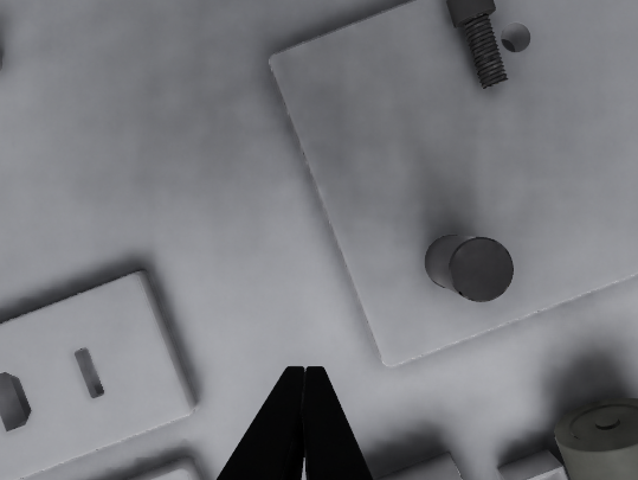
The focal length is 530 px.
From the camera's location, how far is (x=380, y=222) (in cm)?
16.5

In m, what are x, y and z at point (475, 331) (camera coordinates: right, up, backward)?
(0.049, -0.029, -0.164)

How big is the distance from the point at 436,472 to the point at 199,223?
0.113 m

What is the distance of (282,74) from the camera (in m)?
0.165

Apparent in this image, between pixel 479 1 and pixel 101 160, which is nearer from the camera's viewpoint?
pixel 479 1

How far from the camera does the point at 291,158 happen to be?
17.9cm

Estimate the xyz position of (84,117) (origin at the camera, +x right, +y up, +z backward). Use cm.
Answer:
(-8.0, 4.1, -18.1)

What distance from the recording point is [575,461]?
15.5cm

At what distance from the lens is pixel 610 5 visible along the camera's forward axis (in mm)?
161

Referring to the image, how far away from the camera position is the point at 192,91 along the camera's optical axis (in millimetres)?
180

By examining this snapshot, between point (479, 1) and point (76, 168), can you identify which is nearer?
point (479, 1)

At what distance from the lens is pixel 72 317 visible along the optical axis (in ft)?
0.573

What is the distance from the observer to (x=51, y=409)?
0.175 metres

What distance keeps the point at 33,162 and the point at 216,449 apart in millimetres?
116

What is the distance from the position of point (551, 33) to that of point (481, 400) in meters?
0.121

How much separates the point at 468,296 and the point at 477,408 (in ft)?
0.224

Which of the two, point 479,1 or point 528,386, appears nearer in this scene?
point 479,1
